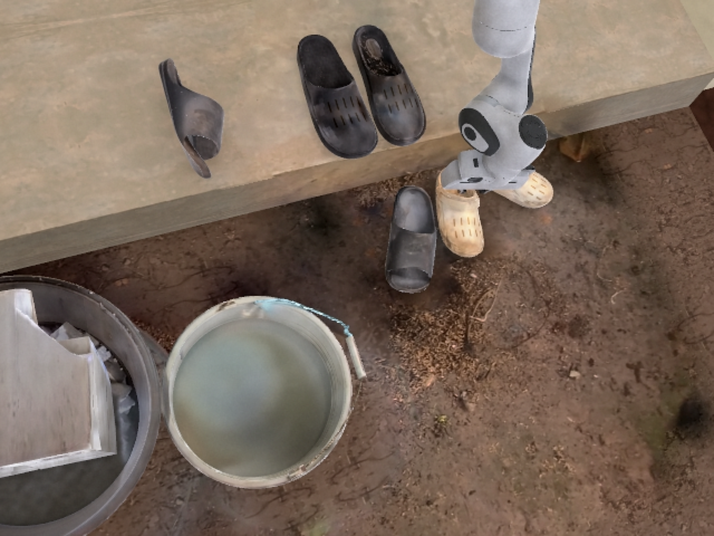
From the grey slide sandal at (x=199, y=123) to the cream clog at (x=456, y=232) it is 625 mm.
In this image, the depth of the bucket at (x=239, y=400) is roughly 1159 mm.
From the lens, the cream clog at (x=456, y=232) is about 1485 mm away.
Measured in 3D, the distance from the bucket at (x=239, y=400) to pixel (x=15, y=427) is 379 mm.
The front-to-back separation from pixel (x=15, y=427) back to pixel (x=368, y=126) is 476 mm.
